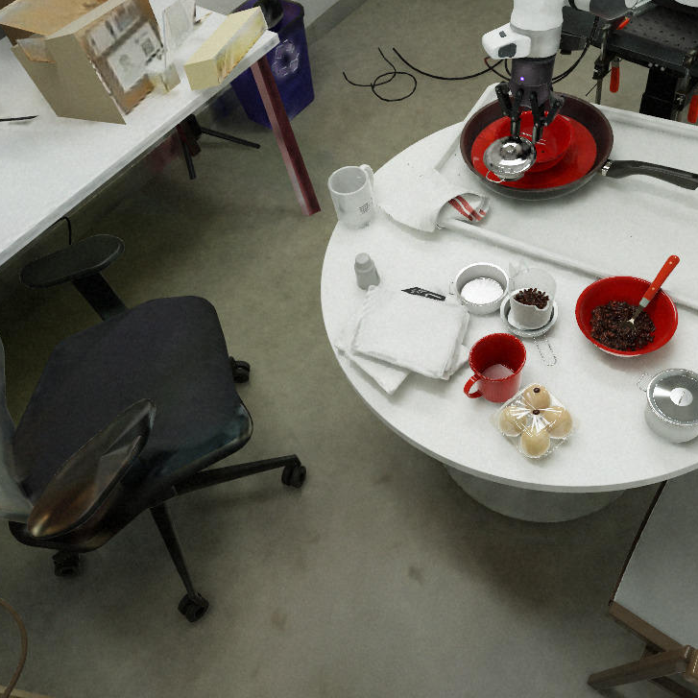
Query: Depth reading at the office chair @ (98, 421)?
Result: 1.55m.
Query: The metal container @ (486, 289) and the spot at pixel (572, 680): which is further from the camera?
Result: The spot at pixel (572, 680).
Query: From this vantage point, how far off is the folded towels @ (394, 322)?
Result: 1.17m.
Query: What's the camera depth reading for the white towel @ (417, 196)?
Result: 1.37m.
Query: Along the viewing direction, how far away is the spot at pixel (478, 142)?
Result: 1.44m.
